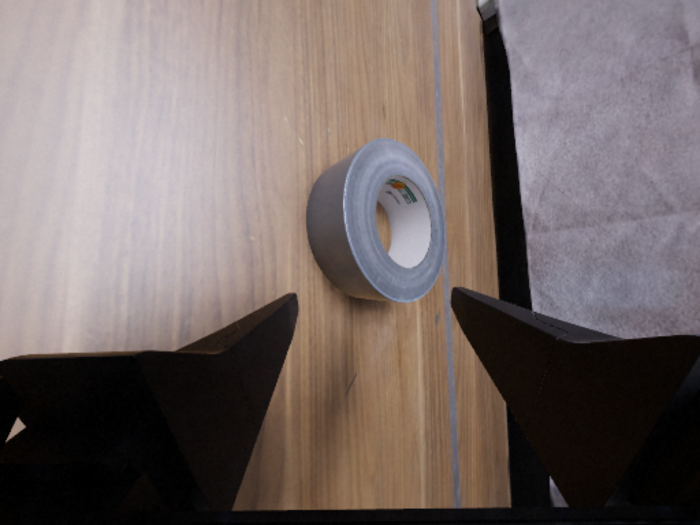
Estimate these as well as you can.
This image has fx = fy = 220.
**Is the point at column 595, row 276 farther from the camera than the point at column 146, row 0? Answer in JSON.**
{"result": true}

**Distance of the grey tape at column 343, row 235 from the lens? (in cm) Answer in JSON.**
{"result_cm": 14.6}

**depth of the point at column 231, row 276
(in cm) Answer in JSON.**
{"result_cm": 14.3}

**Depth-wise, which is further back, the point at column 312, row 264 or the point at column 215, row 279? Answer in JSON.**
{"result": "point at column 312, row 264"}

